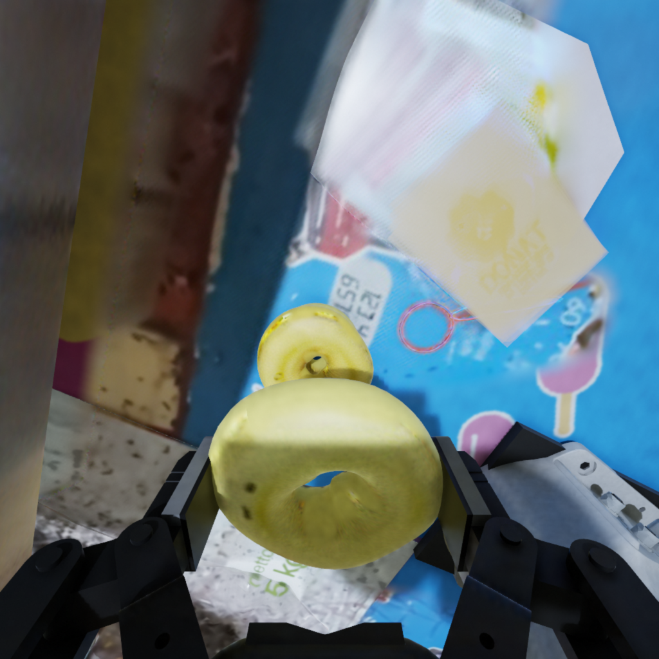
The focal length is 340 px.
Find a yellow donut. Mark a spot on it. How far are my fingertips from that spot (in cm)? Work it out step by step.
Where the fingertips would meet: pixel (327, 451), depth ≈ 13.4 cm
Yellow donut: pixel (343, 530), depth ≈ 11.9 cm
Forward = object depth − fingertip depth = 11.9 − 13.4 = -1.5 cm
Right of the fingertips ≈ 0.6 cm
Down from the fingertips ≈ 2.3 cm
Straight-line distance = √(forward² + right² + down²) = √((-1.5)² + 0.6² + 2.3²) = 2.8 cm
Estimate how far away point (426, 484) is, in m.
0.107
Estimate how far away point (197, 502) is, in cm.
10.1
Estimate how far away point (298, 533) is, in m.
0.121
